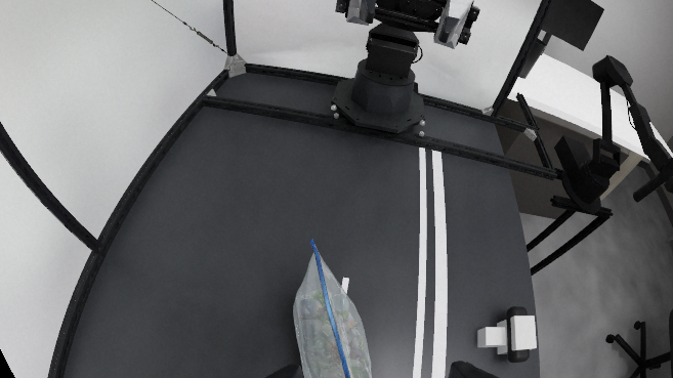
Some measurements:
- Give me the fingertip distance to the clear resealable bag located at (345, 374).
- 12.9 centimeters
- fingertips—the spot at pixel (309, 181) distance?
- 41.7 centimeters
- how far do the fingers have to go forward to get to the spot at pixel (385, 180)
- 43.3 centimeters
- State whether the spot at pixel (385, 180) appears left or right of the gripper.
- right
